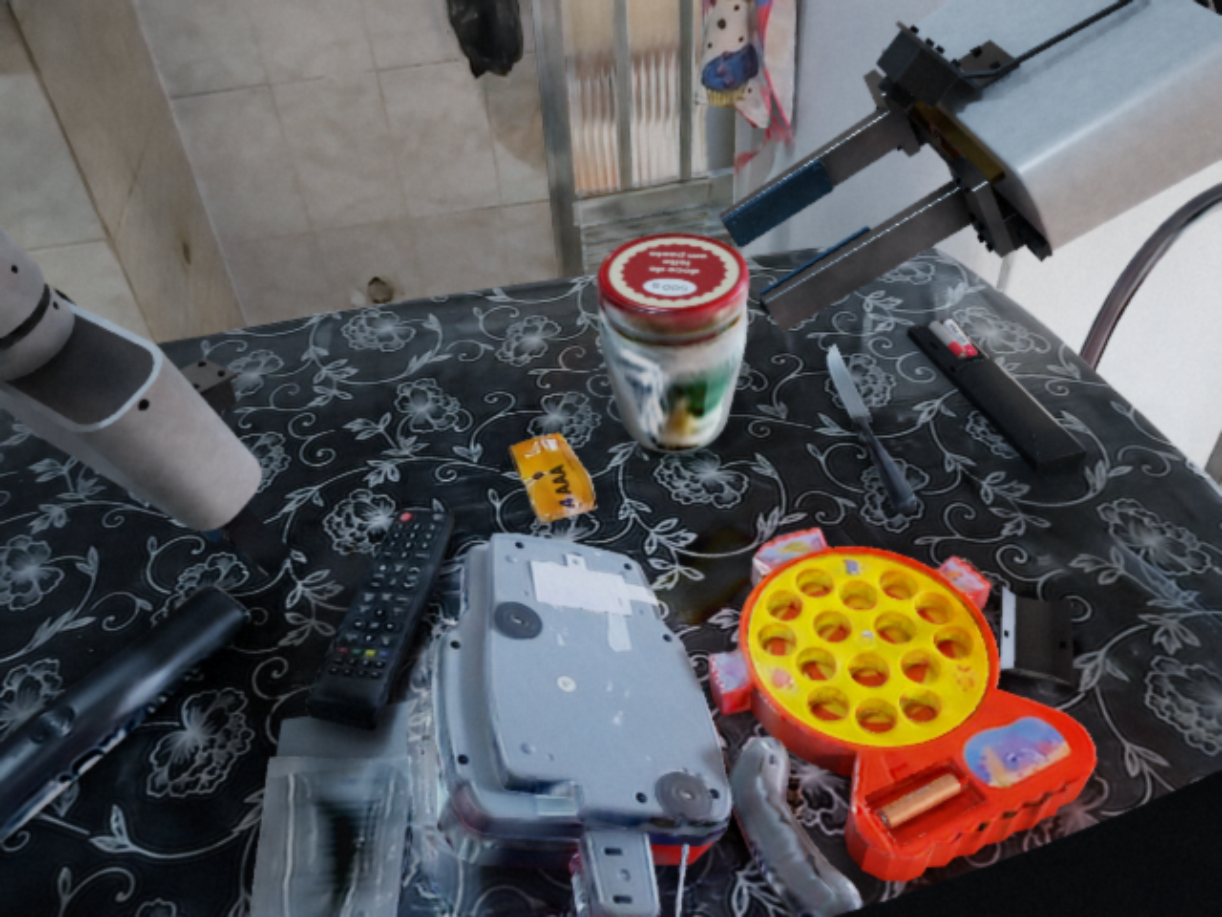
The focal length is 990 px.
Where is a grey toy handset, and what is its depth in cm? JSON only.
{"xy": [799, 870], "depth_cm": 46.2}
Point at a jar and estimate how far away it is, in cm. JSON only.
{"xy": [686, 394], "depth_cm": 67.7}
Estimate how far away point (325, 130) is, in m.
1.837
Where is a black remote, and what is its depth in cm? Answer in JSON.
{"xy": [386, 608], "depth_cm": 60.4}
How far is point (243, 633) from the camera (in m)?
0.625
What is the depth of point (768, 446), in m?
0.732
